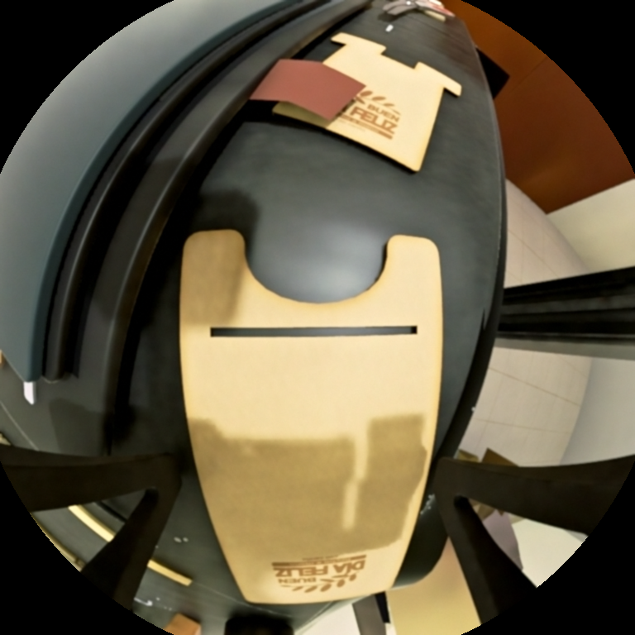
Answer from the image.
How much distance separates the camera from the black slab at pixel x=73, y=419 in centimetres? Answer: Around 4.4 cm
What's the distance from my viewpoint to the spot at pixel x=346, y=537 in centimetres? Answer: Around 6.8 cm
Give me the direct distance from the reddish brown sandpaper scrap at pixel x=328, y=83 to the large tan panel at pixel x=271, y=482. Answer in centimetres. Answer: Around 14.7 cm
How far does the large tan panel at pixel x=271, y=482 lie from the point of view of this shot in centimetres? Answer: Around 6.6 cm
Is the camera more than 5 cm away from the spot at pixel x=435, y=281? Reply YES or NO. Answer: YES
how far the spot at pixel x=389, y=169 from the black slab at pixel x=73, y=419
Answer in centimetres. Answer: Around 14.5 cm
